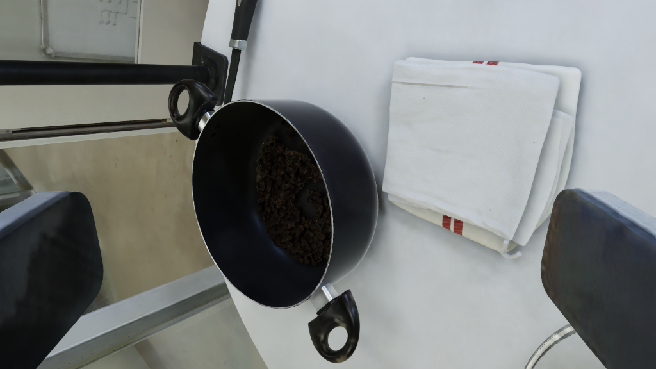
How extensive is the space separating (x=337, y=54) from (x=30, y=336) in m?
0.470

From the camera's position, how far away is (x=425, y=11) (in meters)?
0.415

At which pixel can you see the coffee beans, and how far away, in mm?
[268,165], 582 mm

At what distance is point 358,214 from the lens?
0.436 metres

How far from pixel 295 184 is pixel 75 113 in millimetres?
1304

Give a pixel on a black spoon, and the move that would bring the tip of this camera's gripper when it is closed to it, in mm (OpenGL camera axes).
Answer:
(246,18), offset (-106, 222, -459)

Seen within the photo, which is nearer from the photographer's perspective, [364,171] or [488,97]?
[488,97]

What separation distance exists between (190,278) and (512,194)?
0.845 metres

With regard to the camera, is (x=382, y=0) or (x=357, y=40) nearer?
(x=382, y=0)

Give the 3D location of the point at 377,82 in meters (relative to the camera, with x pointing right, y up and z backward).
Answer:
(0.054, 0.113, -0.466)

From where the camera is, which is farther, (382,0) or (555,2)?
(382,0)

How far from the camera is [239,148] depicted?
59.1 cm

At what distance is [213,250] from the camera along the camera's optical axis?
0.561 meters

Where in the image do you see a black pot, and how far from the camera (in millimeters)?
(346, 164), 432 millimeters

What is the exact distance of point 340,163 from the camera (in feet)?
1.393

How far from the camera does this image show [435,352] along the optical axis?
48.1 centimetres

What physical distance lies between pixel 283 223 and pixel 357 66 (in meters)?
0.237

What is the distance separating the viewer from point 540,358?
1.121 feet

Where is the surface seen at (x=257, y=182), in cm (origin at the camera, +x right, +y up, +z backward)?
(-10.3, 0.3, -61.0)

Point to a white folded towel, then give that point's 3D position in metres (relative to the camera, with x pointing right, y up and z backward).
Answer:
[497, 175], at (0.150, 0.008, -0.372)

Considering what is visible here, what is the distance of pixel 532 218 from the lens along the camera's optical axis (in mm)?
360
